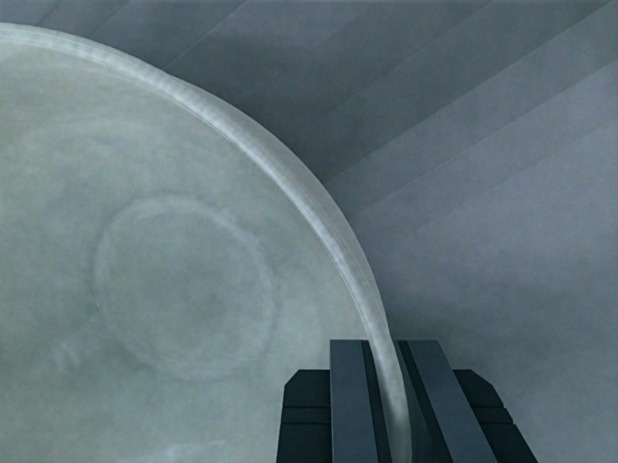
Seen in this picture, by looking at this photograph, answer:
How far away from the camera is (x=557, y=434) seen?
15.8cm

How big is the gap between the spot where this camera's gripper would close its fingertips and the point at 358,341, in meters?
0.012

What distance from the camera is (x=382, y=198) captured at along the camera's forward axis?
152 mm

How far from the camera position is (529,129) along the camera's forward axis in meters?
0.139

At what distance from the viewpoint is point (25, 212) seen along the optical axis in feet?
0.468

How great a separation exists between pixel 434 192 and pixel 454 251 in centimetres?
1.6

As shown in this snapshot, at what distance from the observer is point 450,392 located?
0.277 ft

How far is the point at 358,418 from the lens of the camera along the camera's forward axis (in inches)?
3.09

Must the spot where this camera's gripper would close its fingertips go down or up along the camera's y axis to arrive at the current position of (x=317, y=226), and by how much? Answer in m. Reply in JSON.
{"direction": "up", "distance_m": 0.030}

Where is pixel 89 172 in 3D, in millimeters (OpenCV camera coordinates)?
(-50, -13, 140)

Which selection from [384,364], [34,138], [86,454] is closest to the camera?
[384,364]

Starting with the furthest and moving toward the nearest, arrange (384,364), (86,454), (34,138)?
1. (86,454)
2. (34,138)
3. (384,364)

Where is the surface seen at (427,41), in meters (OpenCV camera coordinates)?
(0.026, -0.041, 0.135)

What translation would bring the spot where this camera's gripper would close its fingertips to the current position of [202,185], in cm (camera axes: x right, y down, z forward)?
(-3.6, -3.9, 3.8)

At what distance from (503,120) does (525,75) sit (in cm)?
1.1

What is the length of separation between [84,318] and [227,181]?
0.183 ft

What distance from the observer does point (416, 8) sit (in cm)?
13.2

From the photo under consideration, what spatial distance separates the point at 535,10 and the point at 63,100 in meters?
0.097

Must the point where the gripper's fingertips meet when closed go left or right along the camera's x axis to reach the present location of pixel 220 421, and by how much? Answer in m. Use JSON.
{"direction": "left", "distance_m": 0.034}

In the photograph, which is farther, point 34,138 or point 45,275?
point 45,275

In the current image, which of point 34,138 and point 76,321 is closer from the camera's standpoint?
point 34,138

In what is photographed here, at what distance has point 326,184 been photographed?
0.154m

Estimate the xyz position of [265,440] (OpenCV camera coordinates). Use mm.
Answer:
(-10, 49, 144)

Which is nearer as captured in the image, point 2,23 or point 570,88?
point 2,23

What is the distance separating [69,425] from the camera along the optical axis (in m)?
0.153

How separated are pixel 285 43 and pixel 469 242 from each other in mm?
64

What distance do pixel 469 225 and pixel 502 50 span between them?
0.133 feet
